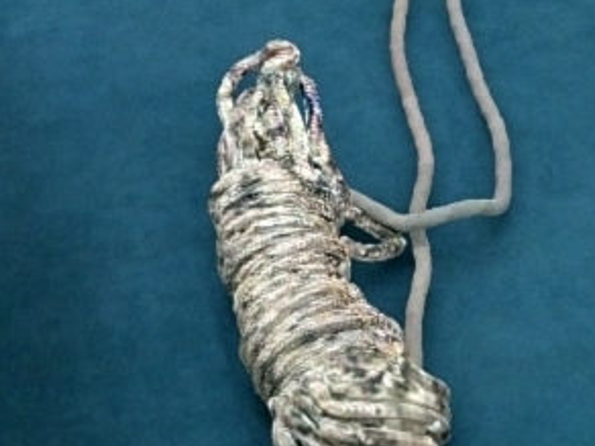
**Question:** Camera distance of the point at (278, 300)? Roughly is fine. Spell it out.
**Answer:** forty-five centimetres

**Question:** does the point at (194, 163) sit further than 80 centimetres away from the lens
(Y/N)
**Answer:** N

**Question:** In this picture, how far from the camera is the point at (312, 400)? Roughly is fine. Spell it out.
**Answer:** forty-two centimetres

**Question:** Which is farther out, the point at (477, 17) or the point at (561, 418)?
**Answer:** the point at (477, 17)

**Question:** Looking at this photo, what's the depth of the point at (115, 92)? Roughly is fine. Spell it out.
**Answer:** fifty-eight centimetres

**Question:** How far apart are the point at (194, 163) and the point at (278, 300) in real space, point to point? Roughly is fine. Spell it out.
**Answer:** eleven centimetres

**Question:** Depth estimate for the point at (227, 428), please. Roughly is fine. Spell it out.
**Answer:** forty-six centimetres

